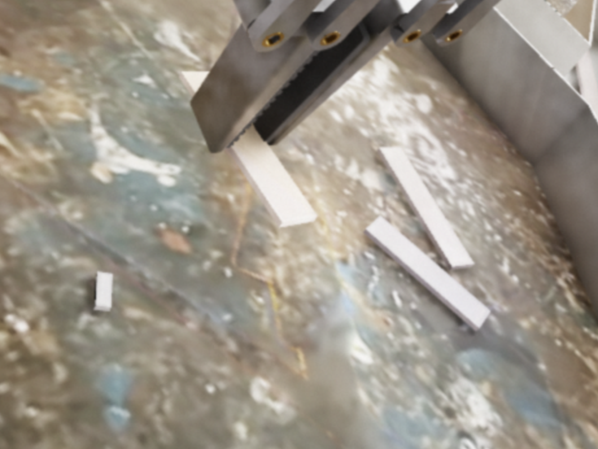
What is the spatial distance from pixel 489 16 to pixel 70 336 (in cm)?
33.2

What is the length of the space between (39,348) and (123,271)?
1.80 inches

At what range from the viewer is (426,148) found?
420 millimetres

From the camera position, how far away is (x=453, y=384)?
0.31 m

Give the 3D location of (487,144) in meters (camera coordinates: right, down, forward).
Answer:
(0.115, -0.049, 0.452)

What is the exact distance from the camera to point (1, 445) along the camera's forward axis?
0.719 feet

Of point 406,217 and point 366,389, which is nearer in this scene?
point 366,389

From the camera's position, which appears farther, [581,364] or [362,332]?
[581,364]

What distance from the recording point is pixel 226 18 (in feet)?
1.38

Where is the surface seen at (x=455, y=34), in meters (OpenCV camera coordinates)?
(0.049, -0.059, 0.230)

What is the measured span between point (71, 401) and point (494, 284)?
216 mm

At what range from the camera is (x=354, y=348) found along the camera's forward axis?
30.2cm

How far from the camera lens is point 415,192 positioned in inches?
15.07

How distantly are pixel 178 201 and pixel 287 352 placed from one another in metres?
0.08

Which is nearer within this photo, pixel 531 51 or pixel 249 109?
pixel 249 109

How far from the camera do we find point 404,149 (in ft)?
1.34

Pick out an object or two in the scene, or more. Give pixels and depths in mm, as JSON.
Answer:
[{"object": "tiny white offcut", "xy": [100, 283], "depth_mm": 266}, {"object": "short strip", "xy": [419, 203], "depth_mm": 379}]

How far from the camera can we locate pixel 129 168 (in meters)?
0.31
